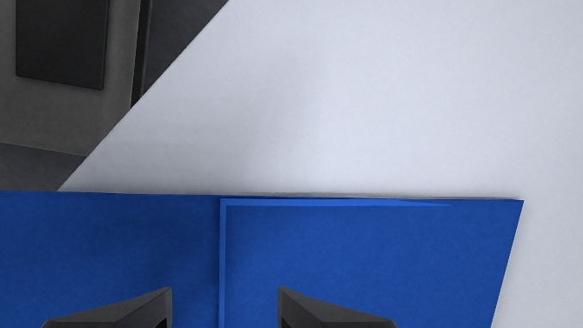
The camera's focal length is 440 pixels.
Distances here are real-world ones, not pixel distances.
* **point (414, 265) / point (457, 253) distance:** 2.2 cm
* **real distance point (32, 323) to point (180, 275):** 8.8 cm
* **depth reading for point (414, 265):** 24.0 cm
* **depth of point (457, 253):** 24.1 cm
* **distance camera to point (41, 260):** 21.4 cm
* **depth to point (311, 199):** 21.8 cm
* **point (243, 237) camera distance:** 22.1 cm
